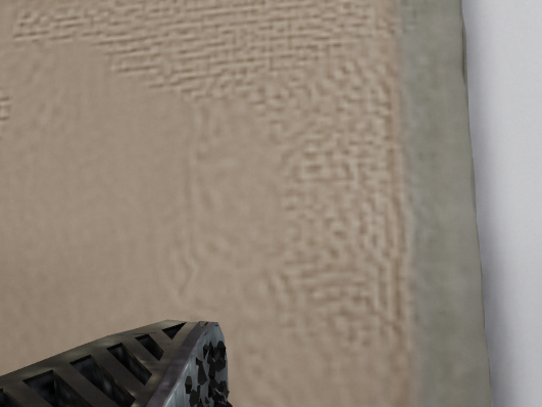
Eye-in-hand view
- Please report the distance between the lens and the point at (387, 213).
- approximately 0.142m
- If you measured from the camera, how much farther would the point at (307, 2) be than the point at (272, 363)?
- approximately 0.025m
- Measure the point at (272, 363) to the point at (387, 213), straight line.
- approximately 0.030m
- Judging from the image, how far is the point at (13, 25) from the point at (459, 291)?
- approximately 0.095m
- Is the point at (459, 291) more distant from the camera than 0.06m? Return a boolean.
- true
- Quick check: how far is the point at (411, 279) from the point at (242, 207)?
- approximately 0.030m
